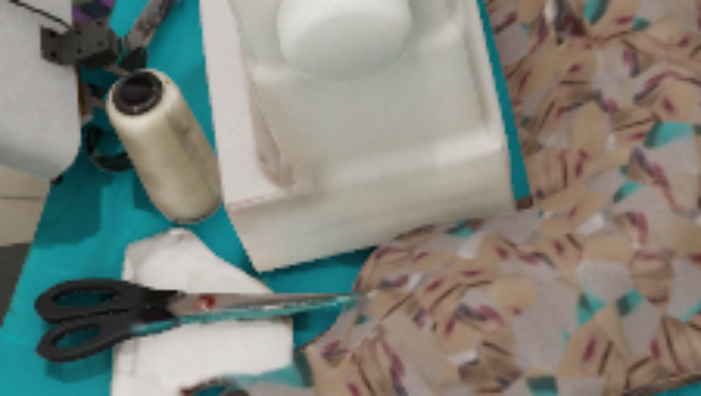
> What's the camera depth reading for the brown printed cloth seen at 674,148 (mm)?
Estimated at 1079 millimetres.
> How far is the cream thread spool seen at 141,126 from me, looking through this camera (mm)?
1107 millimetres from the camera.
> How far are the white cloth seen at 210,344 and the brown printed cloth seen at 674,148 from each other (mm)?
Around 319 millimetres, point to point.
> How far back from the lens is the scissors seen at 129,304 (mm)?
Its depth is about 1154 millimetres.
